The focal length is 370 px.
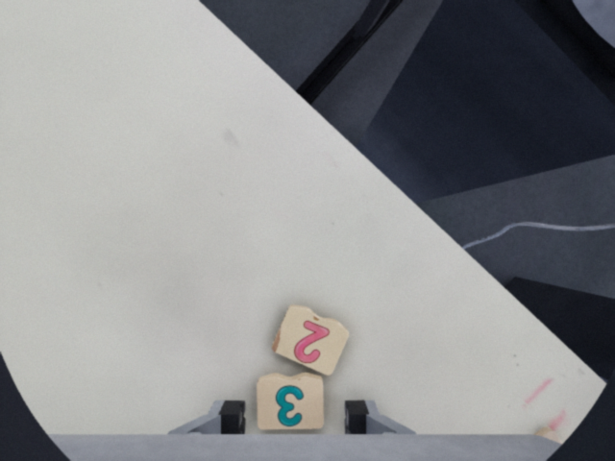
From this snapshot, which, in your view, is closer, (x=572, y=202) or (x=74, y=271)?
(x=74, y=271)

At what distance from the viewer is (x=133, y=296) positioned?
0.205 m

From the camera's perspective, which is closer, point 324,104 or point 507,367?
point 507,367

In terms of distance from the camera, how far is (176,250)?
0.673ft

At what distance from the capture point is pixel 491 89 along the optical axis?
26.4 centimetres

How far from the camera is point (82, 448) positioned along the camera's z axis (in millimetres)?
125

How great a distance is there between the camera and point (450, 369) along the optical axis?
0.674ft

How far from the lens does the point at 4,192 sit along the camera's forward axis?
20.5 centimetres

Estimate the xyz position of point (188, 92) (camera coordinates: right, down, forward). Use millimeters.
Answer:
(-65, -76, 205)

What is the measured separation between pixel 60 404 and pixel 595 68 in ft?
1.120

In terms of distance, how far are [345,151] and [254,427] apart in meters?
0.161

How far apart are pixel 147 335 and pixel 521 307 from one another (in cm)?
20.7

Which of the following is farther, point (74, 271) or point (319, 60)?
point (319, 60)

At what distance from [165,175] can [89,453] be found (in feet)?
0.436

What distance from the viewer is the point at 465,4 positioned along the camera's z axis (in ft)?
0.738

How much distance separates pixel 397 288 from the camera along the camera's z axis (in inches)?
8.08

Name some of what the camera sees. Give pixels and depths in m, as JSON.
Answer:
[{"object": "number tile", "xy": [285, 408], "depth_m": 0.199}]

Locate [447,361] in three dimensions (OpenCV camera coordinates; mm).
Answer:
(77, 72, 205)
